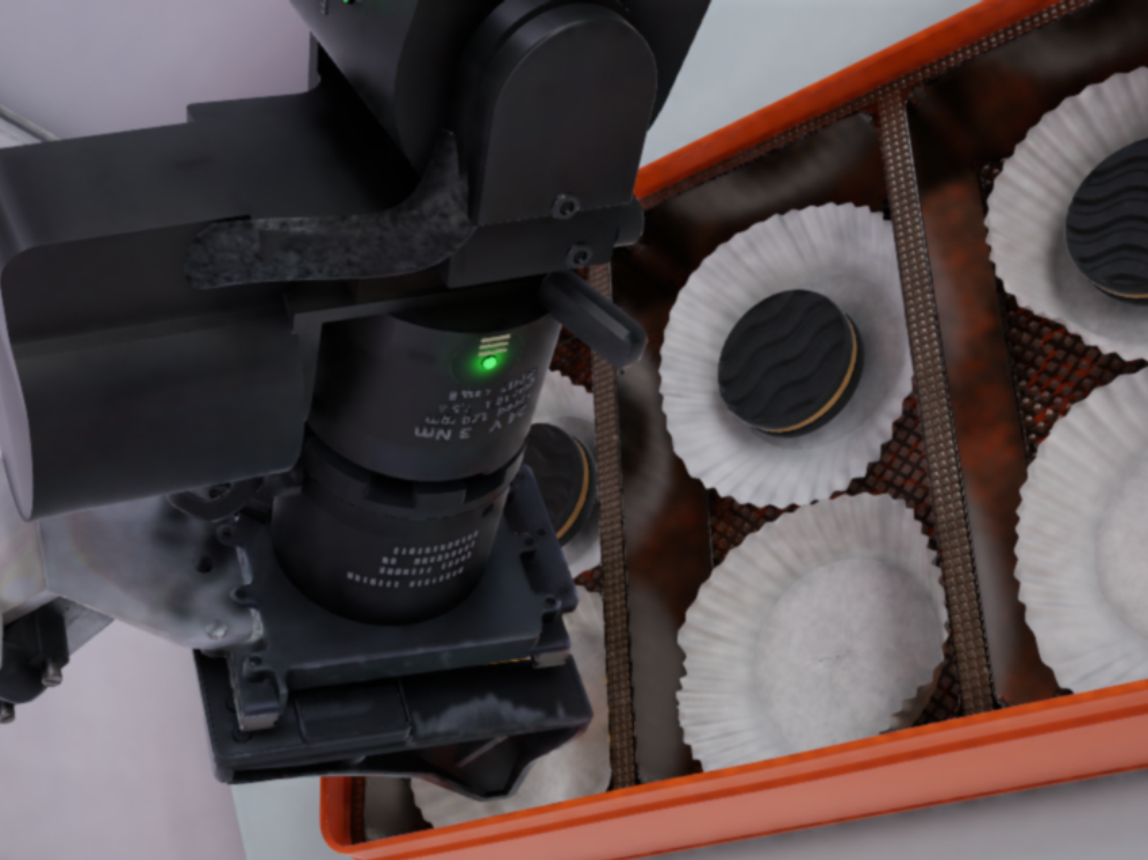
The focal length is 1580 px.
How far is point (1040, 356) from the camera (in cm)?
44.9
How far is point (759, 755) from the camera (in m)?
0.457
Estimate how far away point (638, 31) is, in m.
0.273
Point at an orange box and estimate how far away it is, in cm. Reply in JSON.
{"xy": [686, 816], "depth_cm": 44.0}
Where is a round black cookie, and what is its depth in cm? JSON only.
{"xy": [811, 361], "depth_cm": 48.1}
